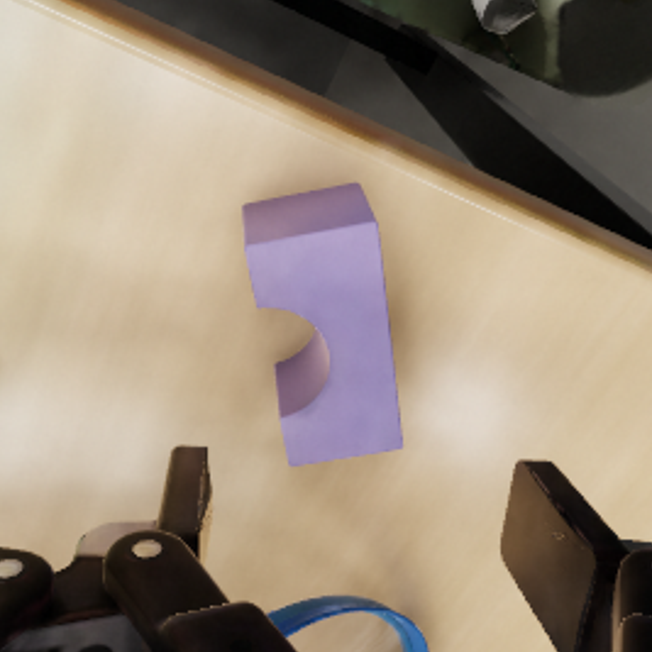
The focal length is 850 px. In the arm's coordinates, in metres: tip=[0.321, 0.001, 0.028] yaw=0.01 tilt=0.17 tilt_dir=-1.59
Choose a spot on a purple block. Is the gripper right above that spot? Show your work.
Purple block: pixel (338, 264)
Spot straight below the gripper: (318, 308)
Gap right in the image ≈ 0.004 m
Gap up in the image ≈ 0.013 m
Image right, in the arm's axes = (cos(yaw), sin(yaw)) = (cos(0.01), sin(0.01)) = (1.000, 0.010)
Image up, in the arm's axes = (-sin(yaw), cos(yaw)) = (-0.010, 1.000)
Move = gap right * image right + gap up * image up = 0.004 * (1.000, 0.010) + 0.013 * (-0.010, 1.000) = (0.004, 0.013) m
Goal = tip + move = (0.321, 0.001) + (0.004, 0.013) = (0.325, 0.014) m
Length of the move = sqrt(0.004^2 + 0.013^2) = 0.014 m
Lined up (within 0.02 m)? 0.014 < 0.02, so yes
